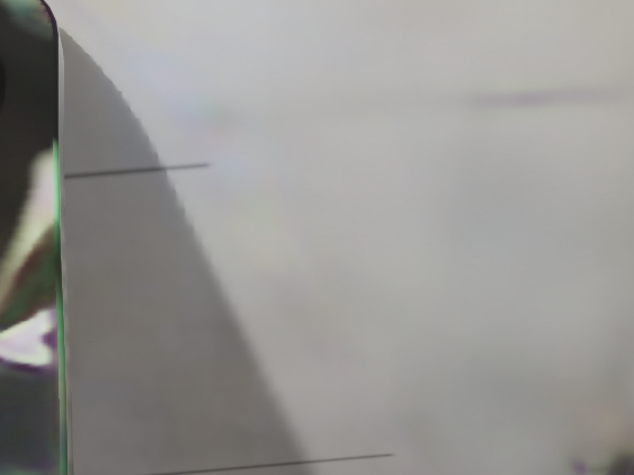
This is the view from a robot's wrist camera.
lens-to-point at (212, 16) distance: 615 mm.
Euclidean the point at (212, 16)–the point at (224, 155): 92 mm.
the point at (525, 363) depth: 861 mm.
